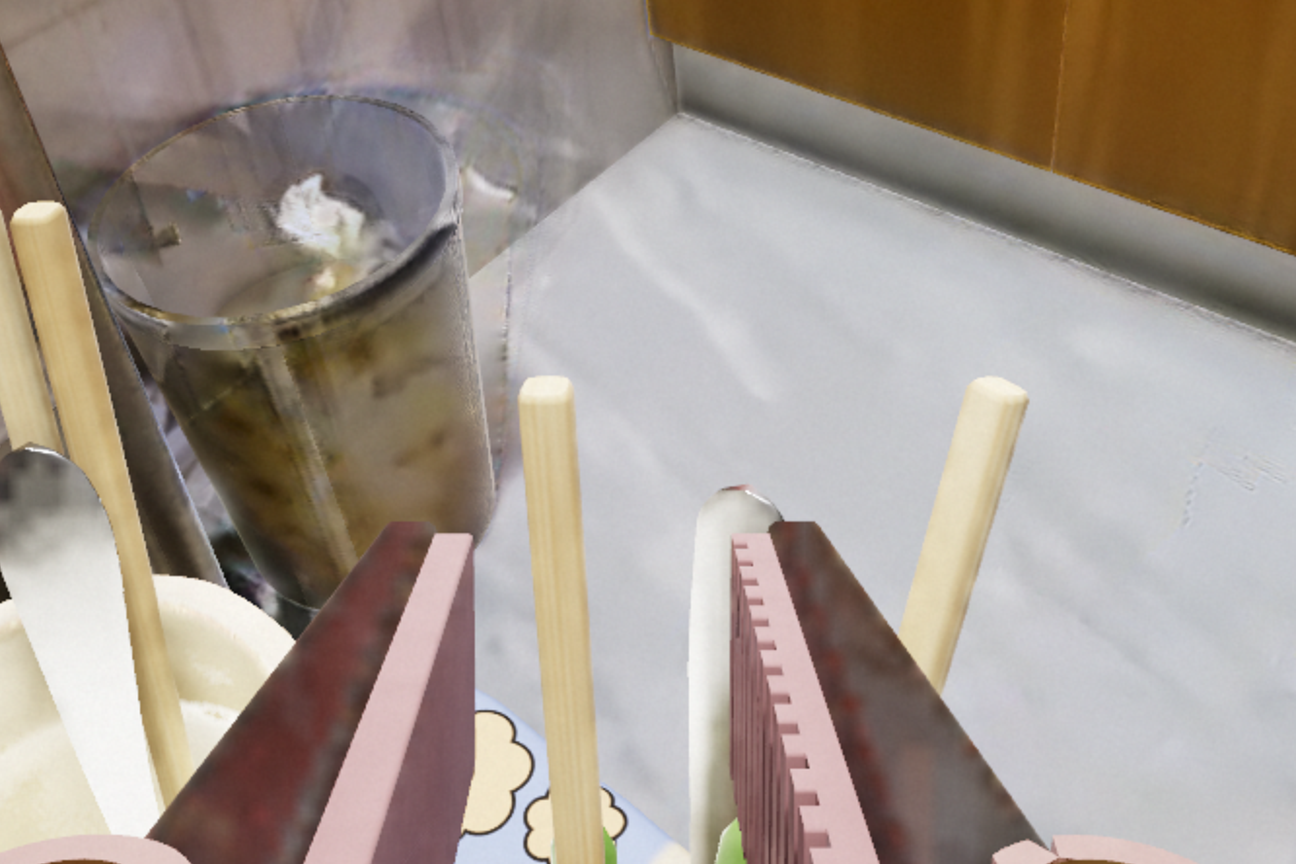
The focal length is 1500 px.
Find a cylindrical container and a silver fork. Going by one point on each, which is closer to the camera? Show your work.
Cylindrical container: at (359, 347), depth ≈ 92.3 cm
Silver fork: at (76, 549), depth ≈ 22.4 cm
Compare the depths: 22.4 < 92.3
Answer: silver fork
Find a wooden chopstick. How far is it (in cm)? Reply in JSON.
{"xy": [555, 555], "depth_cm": 18.0}
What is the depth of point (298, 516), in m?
1.01
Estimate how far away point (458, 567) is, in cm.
11.1
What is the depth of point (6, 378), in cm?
21.7
